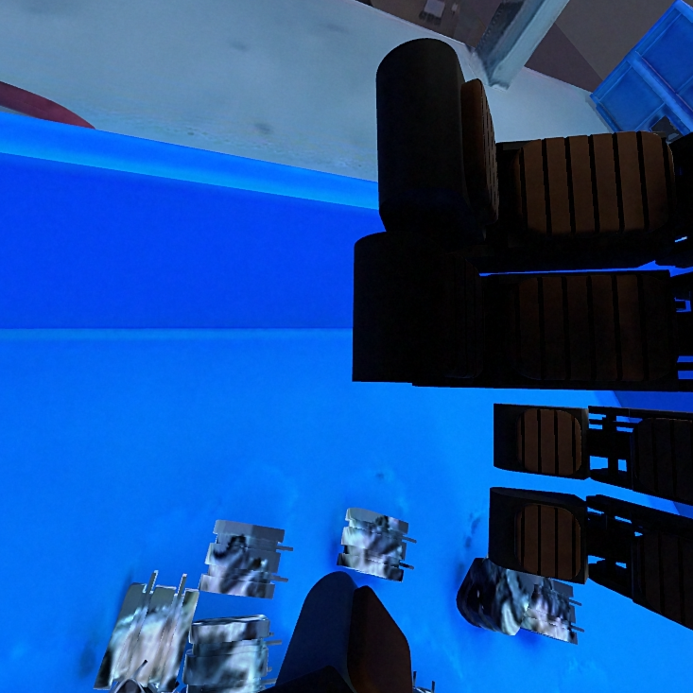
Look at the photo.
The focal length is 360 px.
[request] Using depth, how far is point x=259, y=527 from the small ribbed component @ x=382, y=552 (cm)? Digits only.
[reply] 4
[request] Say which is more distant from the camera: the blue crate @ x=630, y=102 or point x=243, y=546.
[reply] blue crate @ x=630, y=102
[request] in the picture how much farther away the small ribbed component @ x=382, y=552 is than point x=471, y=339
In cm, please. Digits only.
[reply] 7
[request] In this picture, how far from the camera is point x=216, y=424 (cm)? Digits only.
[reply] 14
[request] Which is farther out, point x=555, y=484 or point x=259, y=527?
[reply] point x=555, y=484
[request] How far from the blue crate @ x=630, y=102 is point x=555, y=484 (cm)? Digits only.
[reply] 58
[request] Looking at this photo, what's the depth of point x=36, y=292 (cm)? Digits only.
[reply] 12
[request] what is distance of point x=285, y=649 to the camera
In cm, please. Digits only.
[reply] 12
